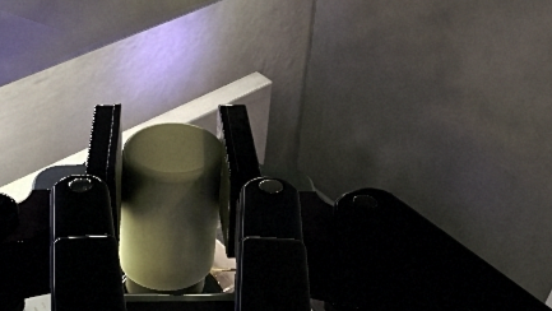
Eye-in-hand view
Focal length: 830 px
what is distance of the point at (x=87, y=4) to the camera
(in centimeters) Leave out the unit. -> 24.3
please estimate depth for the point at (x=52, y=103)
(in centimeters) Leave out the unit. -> 67.1
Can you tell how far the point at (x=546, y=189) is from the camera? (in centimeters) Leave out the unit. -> 69.3
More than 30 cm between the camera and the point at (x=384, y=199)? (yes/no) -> no
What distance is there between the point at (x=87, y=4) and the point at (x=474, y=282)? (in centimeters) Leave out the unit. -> 14.4
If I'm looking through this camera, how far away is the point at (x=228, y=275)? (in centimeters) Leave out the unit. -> 77.6
